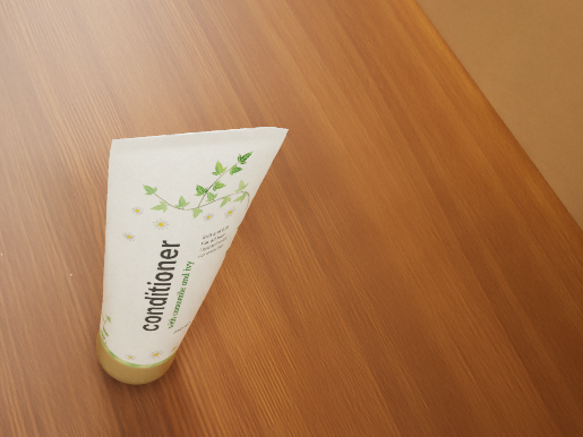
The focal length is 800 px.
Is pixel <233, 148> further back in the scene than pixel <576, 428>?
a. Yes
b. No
b.
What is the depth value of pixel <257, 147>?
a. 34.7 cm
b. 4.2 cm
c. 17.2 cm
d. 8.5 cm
a.
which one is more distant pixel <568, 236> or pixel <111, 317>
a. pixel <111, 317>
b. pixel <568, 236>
b.
